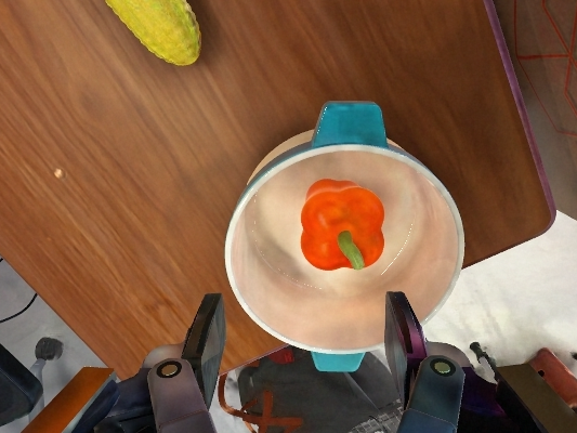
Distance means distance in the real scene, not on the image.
Operator: Based on this photo, what's the distance between the spot at pixel x=171, y=228 and the spot at pixel x=350, y=73? Tell me briefly.
Robot: Looks like 5.9 in.
Operator: Which is further into the scene, the spot at pixel x=25, y=184 or the orange-red bell pepper seen at x=353, y=236? Tell me briefly.
Robot: the spot at pixel x=25, y=184
Operator: How far off is the spot at pixel x=464, y=259 from whoever took this picture? Tell me briefly.
Robot: Estimated at 11.3 in.
Operator: Which one is more distant from the lens: the spot at pixel x=171, y=228 or the spot at pixel x=313, y=22? Tell me briefly.
Robot: I think the spot at pixel x=171, y=228.
Operator: How much is the distance from the spot at pixel x=303, y=64 to the orange-red bell pepper seen at x=353, y=236? Tell me briefly.
Robot: Estimated: 4.0 in.
Operator: depth of the spot at pixel x=350, y=73
Tell me briefly.
Robot: Around 9.4 in.
Operator: Let me know the depth of the spot at pixel x=464, y=34. Tell me briefly.
Robot: About 9.0 in from the camera.
Operator: If you stretched a string from the spot at pixel x=313, y=22 straight to the spot at pixel x=464, y=34, how long would it be? Tell me briefly.
Robot: My estimate is 3.3 in.
